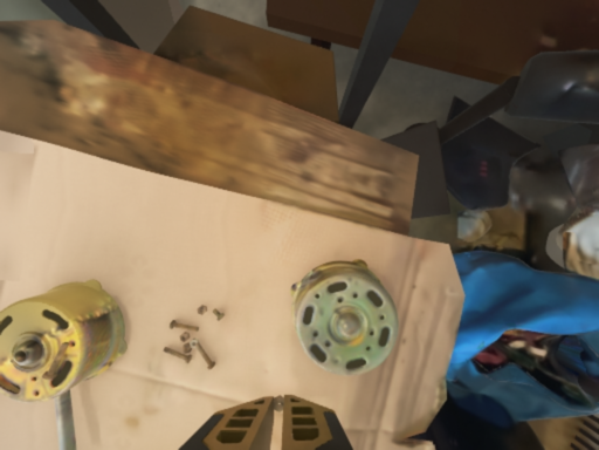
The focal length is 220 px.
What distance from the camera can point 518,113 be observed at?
377 millimetres

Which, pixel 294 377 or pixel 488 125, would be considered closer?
pixel 294 377

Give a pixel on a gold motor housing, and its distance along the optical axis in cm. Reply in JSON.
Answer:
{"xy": [28, 335], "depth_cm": 15.4}

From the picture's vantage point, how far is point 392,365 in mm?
187

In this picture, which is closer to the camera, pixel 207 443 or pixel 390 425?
pixel 207 443

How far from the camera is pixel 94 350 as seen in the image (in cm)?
16.4

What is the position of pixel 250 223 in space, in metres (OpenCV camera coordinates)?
(-0.043, -0.002, 0.190)

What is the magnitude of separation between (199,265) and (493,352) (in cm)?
65.4

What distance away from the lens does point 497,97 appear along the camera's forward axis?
0.400 m

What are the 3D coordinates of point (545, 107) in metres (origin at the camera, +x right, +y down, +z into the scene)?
(0.398, -0.190, 0.350)

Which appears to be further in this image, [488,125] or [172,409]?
[488,125]

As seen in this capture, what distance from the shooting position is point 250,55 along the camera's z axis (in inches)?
10.63

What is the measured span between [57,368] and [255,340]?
0.139 metres

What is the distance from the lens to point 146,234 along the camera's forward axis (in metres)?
0.190

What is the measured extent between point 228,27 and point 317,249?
29.8 centimetres

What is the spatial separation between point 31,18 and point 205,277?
27.75 inches

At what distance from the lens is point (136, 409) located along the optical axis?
18.6cm

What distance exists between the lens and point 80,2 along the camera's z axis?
0.309 metres
